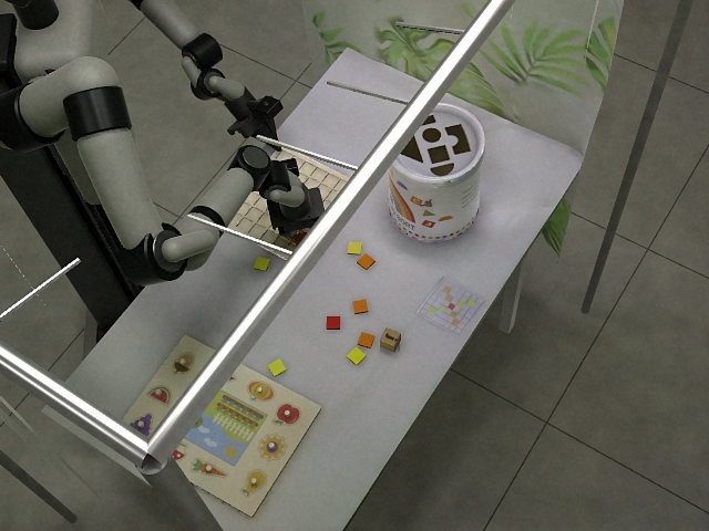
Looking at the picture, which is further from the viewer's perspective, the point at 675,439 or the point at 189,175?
the point at 189,175

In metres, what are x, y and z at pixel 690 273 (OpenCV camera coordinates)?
(0.920, 0.023, 2.630)

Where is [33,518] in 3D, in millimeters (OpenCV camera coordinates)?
(-800, 631, 2398)

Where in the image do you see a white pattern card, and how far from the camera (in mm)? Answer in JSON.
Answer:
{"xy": [448, 298], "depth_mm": 1802}

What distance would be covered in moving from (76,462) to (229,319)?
2.970 ft

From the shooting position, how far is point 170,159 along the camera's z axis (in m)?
2.927

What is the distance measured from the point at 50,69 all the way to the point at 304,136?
66.1 centimetres

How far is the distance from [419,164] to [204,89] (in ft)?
1.525

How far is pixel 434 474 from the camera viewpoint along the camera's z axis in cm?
239.4

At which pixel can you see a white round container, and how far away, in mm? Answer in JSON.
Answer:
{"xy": [451, 221], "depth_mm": 1811}

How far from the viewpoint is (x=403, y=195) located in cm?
176.1

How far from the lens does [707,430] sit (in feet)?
7.901

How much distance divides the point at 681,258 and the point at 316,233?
86.43 inches

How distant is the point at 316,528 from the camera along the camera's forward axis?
5.264ft

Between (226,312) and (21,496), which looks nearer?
(226,312)

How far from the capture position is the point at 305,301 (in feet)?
5.966

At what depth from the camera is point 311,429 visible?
169.1 cm

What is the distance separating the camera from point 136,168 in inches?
55.00
